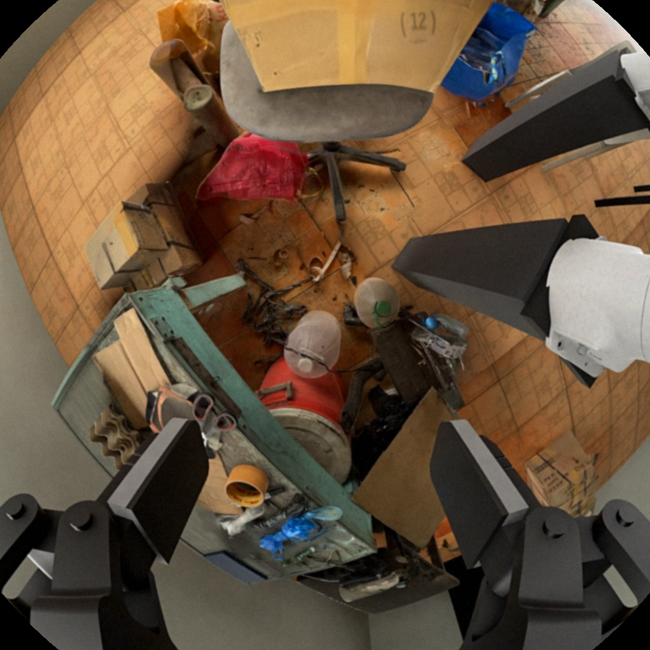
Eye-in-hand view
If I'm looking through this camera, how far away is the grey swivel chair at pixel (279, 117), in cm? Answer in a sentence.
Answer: The distance between the camera and the grey swivel chair at pixel (279, 117) comes out to 40.5cm.
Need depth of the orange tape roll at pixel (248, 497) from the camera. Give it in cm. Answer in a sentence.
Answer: The camera depth at the orange tape roll at pixel (248, 497) is 50.5cm.
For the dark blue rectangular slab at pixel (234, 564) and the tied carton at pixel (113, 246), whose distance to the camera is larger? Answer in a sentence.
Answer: Comparing the dark blue rectangular slab at pixel (234, 564) with the tied carton at pixel (113, 246), the object at greater depth is the tied carton.
